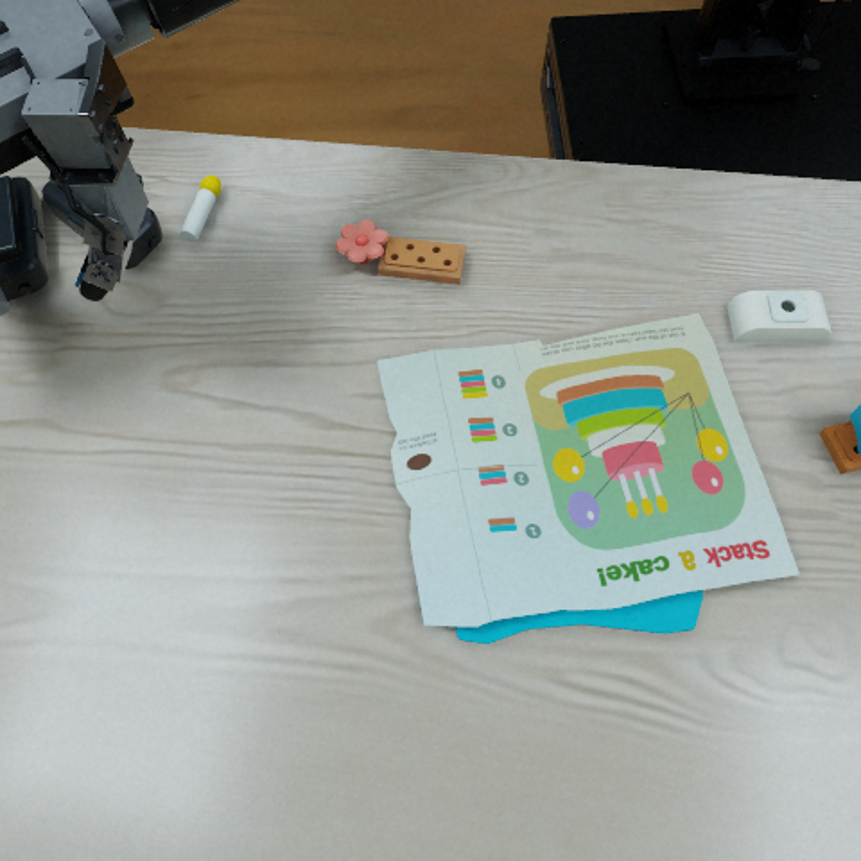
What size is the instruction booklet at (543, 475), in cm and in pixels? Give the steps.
Real span: about 23.5 cm
Opposite edges: (401, 496), (751, 445)
Span in pixels = sqrt((751 - 401)^2 + (496 - 445)^2) = 354 px
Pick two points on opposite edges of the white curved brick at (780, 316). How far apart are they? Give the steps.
Real span: about 3.7 cm
Opposite edges: (780, 290), (780, 342)
Span in pixels = 342 - 290 = 52 px
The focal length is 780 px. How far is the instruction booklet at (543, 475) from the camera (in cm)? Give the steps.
Depth = focal length * real span / span in pixels = 780 * 23.5 / 354 = 51.8 cm
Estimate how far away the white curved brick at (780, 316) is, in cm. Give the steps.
Depth = focal length * real span / span in pixels = 780 * 3.7 / 52 = 55.5 cm
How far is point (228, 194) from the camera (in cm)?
65.0
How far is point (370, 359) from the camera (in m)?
0.570
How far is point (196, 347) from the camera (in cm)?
58.3
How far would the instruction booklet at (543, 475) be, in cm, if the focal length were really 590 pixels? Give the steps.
Depth = focal length * real span / span in pixels = 590 * 23.5 / 354 = 39.2 cm
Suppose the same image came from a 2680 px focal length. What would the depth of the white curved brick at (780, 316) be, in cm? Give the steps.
Depth = focal length * real span / span in pixels = 2680 * 3.7 / 52 = 190.7 cm
